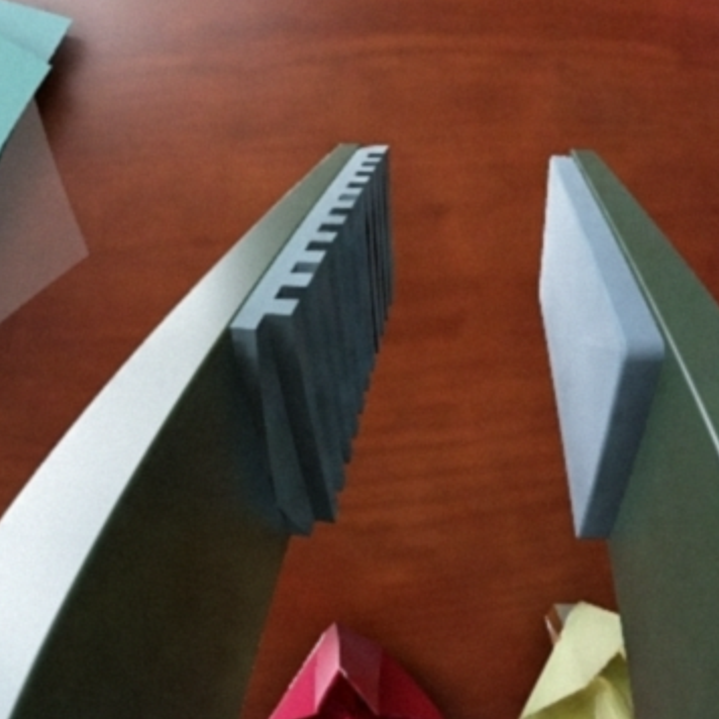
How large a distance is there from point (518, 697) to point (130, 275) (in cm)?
15.3

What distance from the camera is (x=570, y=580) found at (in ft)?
0.437

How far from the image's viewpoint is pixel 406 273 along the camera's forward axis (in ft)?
0.429

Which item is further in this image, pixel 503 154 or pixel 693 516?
pixel 503 154

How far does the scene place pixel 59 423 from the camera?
5.28 inches

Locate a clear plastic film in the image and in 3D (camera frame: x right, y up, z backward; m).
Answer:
(9, 261), at (-0.097, 0.021, -0.130)

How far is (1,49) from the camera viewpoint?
0.122 meters

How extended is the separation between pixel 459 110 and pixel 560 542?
116 millimetres

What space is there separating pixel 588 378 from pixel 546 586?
4.37 inches

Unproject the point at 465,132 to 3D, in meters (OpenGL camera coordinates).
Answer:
(0.026, 0.057, -0.129)

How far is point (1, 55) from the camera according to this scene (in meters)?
0.122

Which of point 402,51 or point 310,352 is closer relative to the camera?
point 310,352

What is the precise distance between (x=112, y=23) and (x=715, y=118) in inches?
7.21

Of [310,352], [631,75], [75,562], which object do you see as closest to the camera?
[75,562]

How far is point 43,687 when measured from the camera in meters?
0.018

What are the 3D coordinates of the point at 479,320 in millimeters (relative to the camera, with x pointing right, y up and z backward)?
(29, 9, -131)

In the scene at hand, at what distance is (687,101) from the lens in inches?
5.01

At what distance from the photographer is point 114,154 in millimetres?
131
